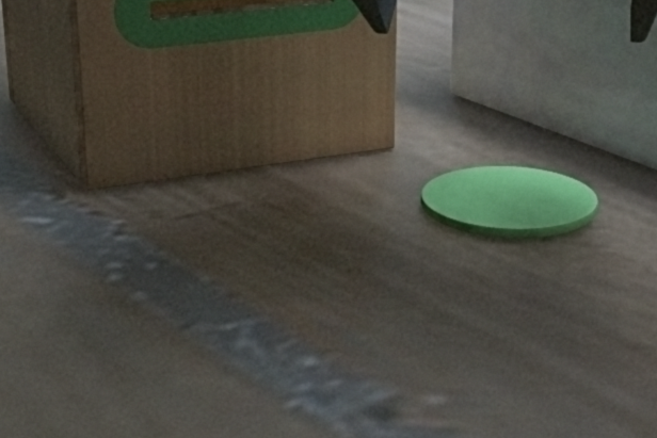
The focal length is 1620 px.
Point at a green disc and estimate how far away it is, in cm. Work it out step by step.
Pixel: (496, 210)
Opposite edges: (421, 201), (598, 201)
Size in the image = 598 - 421 = 177 px
Real size ~ 4.3 cm
Depth = focal length * real size / size in the image = 1620 * 4.3 / 177 = 39.4 cm
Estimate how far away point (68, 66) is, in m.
0.401
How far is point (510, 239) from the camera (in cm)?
38.3
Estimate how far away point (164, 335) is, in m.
0.332
